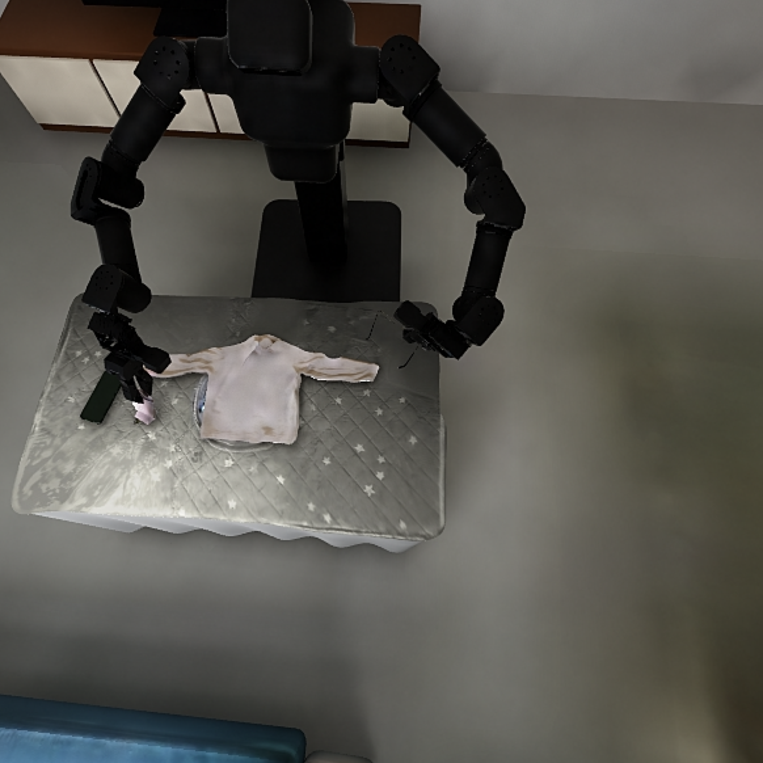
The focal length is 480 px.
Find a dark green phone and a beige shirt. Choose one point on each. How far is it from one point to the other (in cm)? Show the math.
Dark green phone: pixel (100, 395), depth ≈ 136.8 cm
Beige shirt: pixel (249, 392), depth ≈ 136.9 cm
Offset across the image ≈ 43.0 cm
Depth offset = 136.9 - 136.8 = 0.1 cm
Distance = sqrt(offset across the image^2 + depth offset^2) = sqrt(43.0^2 + 0.1^2) = 43.0 cm
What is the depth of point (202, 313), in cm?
146.7
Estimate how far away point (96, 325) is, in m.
1.069
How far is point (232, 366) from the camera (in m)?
1.395
